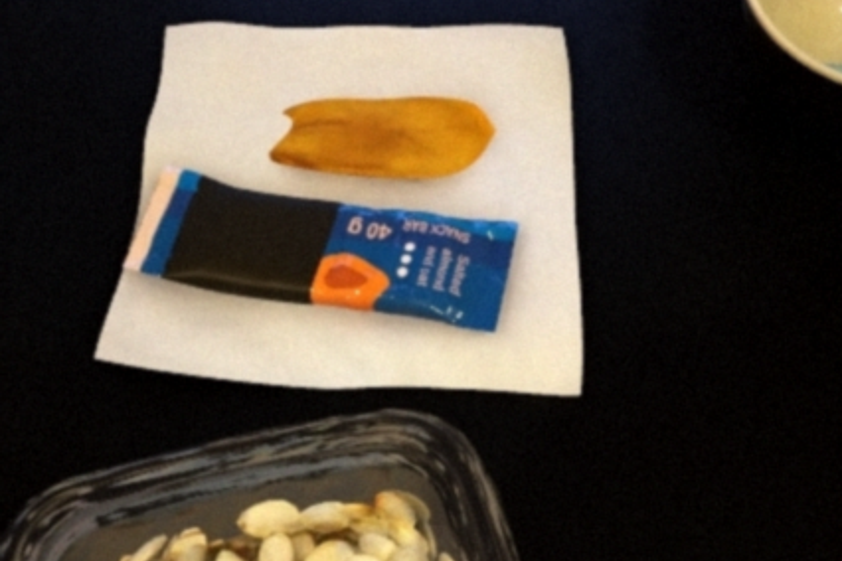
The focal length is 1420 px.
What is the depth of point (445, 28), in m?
0.59
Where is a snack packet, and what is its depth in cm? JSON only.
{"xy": [325, 267], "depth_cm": 51.1}
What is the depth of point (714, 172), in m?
0.56
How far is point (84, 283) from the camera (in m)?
0.52
